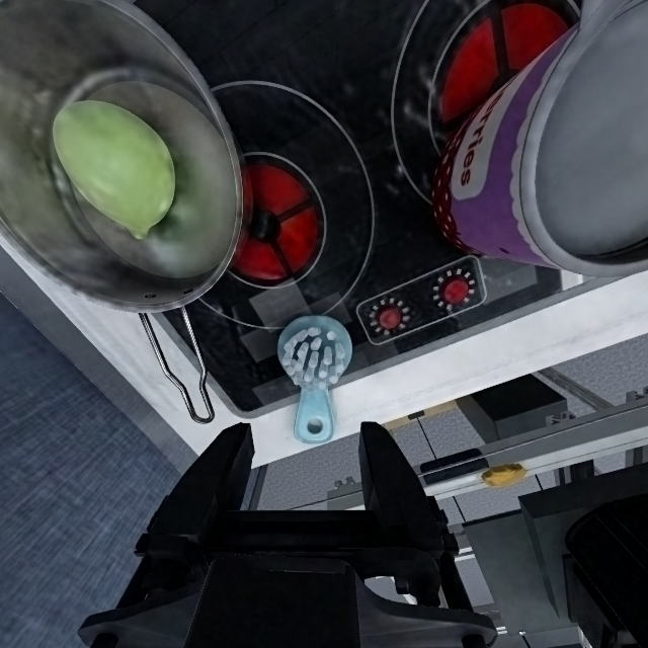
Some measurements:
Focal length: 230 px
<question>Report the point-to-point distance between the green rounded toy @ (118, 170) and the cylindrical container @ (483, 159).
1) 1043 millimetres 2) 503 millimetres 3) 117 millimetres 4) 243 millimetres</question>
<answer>3</answer>
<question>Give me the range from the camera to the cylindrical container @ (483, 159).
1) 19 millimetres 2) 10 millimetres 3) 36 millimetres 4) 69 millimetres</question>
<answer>4</answer>
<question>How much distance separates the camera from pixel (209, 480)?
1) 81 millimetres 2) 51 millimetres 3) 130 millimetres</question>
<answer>1</answer>
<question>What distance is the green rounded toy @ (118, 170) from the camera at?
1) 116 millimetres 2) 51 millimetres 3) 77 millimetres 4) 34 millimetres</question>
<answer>3</answer>
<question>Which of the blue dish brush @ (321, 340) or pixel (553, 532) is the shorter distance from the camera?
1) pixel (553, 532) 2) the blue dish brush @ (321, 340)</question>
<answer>2</answer>
